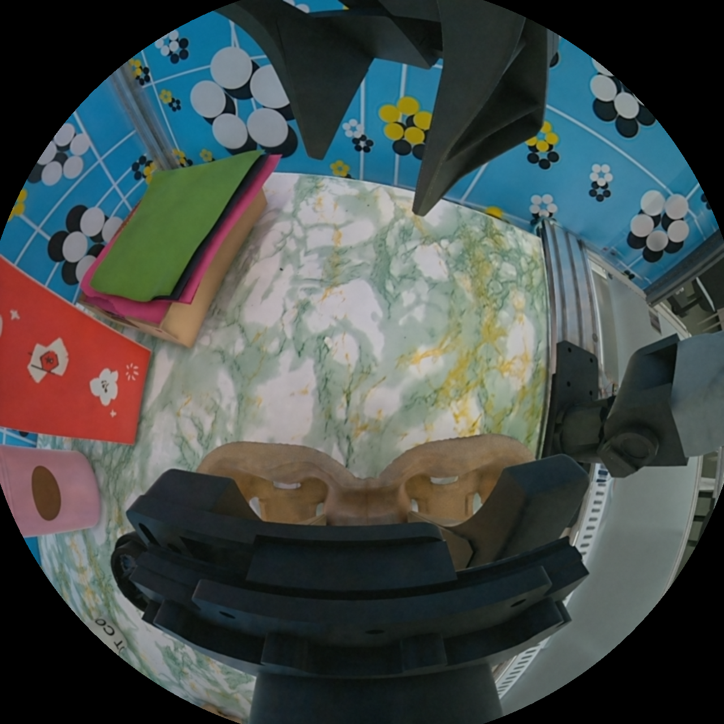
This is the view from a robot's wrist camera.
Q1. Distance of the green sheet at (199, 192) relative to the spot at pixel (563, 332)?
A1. About 0.449 metres

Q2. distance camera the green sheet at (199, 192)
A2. About 0.213 metres

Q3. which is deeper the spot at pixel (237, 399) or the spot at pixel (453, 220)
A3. The spot at pixel (453, 220)

